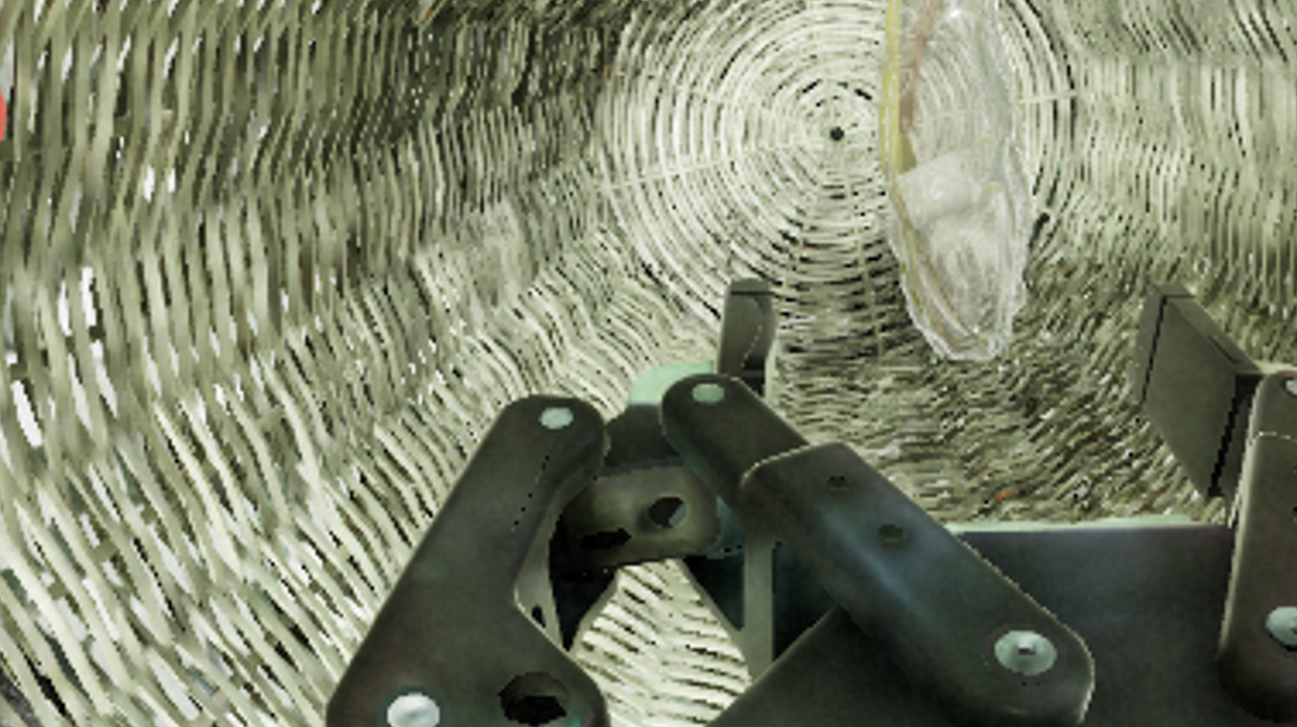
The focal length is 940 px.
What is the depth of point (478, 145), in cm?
24.7
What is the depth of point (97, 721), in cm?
10.6
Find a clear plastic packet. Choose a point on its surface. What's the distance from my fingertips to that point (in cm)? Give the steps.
Where the fingertips would meet: pixel (953, 314), depth: about 16.9 cm
Clear plastic packet: pixel (935, 200), depth: about 29.9 cm
Ahead = object depth - fingertip depth = 29.9 - 16.9 = 13.0 cm
Right of the fingertips: about 1.8 cm
Down from the fingertips: about -3.3 cm
Total distance = sqrt(ahead^2 + right^2 + down^2) = sqrt(13.0^2 + 1.8^2 + (-3.3)^2) = 13.5 cm
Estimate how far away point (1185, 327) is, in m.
0.143
